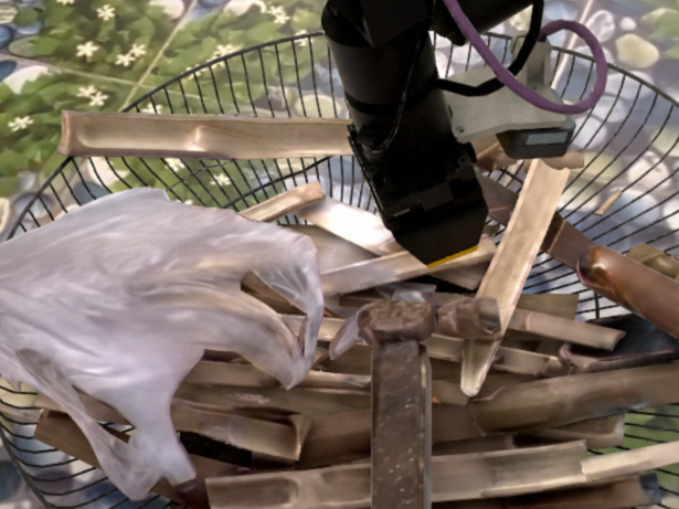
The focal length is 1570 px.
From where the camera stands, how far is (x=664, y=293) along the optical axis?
0.975m

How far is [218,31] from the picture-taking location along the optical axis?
5.455ft

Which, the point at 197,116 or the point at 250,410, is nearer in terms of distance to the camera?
the point at 250,410

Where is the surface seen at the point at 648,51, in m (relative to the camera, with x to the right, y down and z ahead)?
(0.311, -0.205, 1.581)

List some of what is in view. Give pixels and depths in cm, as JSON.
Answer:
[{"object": "round wire basket", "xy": [39, 495], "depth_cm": 91.0}, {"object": "long wood split", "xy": [573, 469], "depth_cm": 92.5}, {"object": "brown hammer", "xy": [391, 501], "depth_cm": 86.7}, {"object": "long brown strip", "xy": [568, 394], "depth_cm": 96.2}, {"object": "translucent plastic bag", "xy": [74, 285], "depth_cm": 91.0}]

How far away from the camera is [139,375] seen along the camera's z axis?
922 millimetres

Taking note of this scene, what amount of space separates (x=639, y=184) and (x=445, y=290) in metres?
0.455

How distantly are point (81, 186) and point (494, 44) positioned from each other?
44.5 cm

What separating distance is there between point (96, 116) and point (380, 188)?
25.9cm

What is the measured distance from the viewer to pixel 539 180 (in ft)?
3.559

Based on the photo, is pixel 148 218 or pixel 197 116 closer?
pixel 148 218

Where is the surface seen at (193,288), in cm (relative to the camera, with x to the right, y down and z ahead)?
(-8.9, 2.1, 95.4)

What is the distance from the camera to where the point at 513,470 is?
0.931 metres

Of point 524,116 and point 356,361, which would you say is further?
point 356,361

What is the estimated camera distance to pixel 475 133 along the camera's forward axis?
3.077 feet

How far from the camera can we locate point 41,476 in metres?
1.312

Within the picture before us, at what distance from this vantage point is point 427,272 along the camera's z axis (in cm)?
104.1

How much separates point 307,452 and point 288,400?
0.052 m
